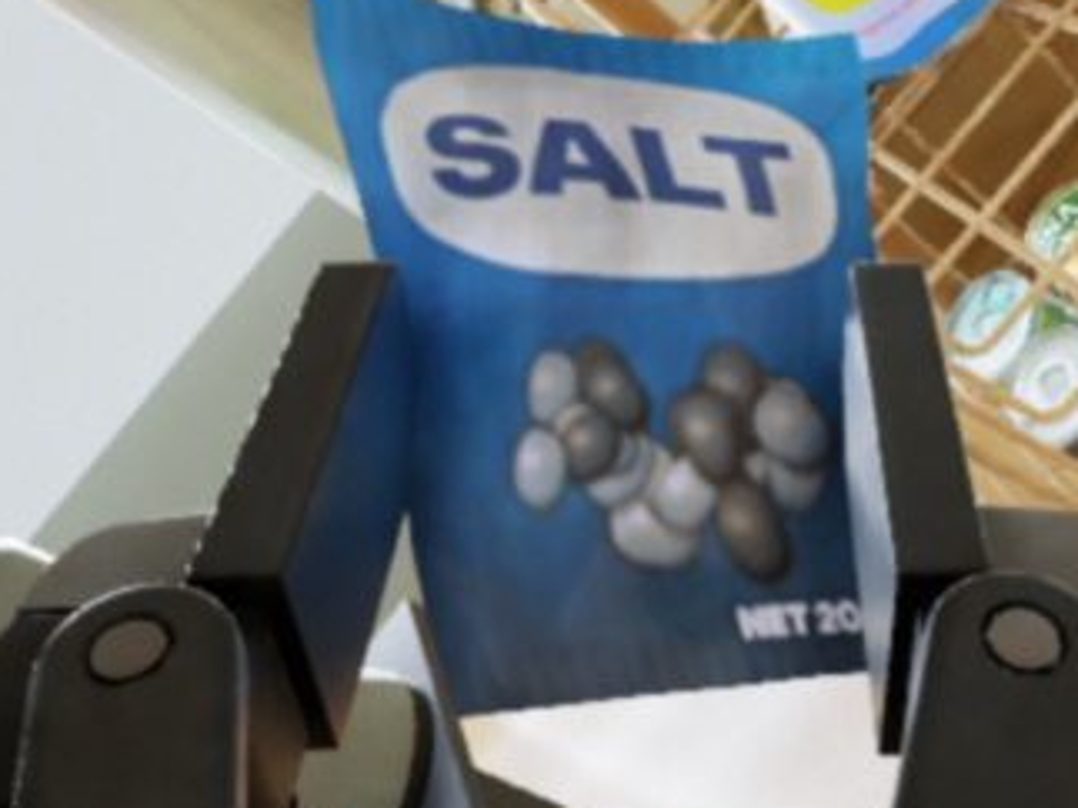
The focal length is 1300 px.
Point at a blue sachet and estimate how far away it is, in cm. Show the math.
Pixel: (595, 188)
Edge pixels: (587, 33), (660, 694)
Span in the image = sqrt((660 - 587)^2 + (694 - 33)^2) = 665 px
True span: about 7.2 cm
Depth = focal length * true span / span in the image = 1300 * 7.2 / 665 = 14.1 cm
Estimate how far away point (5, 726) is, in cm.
8.3
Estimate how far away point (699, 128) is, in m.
0.14
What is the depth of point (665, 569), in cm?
12.5
